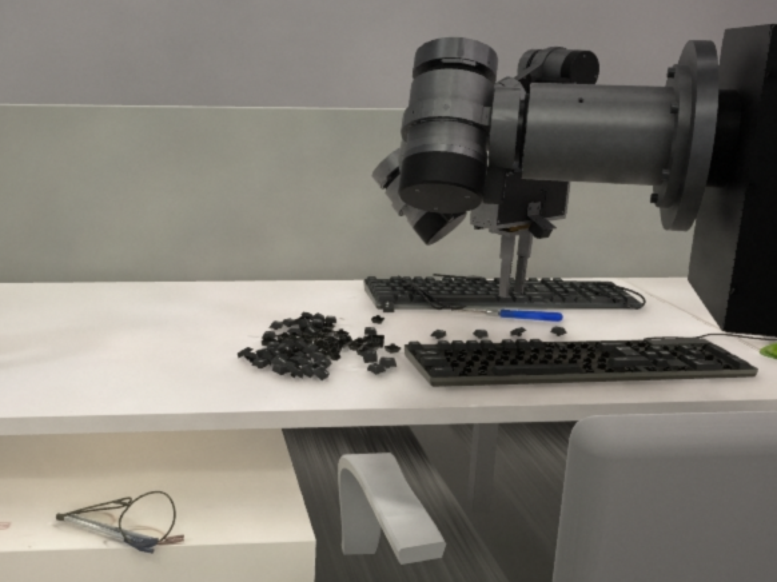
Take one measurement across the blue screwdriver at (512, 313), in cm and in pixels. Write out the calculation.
Actual size ≈ 16.1 cm
Edges: (457, 309), (563, 317)
Size in the image = √((563 - 457)² + (317 - 309)²) = 106 px
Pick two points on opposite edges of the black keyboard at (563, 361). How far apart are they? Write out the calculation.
Actual size ≈ 44.1 cm
Edges: (412, 364), (740, 358)
Size in the image = √((740 - 412)² + (364 - 358)²) = 328 px
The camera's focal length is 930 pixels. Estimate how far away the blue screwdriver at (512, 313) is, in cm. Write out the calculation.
Distance = focal length × actual size / size in the image = 930 × 16.1 / 106 = 141.3 cm
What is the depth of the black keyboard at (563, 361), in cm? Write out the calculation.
Distance = focal length × actual size / size in the image = 930 × 44.1 / 328 = 125.0 cm
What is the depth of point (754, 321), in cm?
71.0
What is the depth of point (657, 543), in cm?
53.3
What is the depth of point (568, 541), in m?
0.54
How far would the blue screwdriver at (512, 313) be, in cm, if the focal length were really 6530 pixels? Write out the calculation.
Distance = focal length × actual size / size in the image = 6530 × 16.1 / 106 = 991.8 cm
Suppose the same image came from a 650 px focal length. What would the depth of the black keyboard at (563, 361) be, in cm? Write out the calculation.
Distance = focal length × actual size / size in the image = 650 × 44.1 / 328 = 87.4 cm
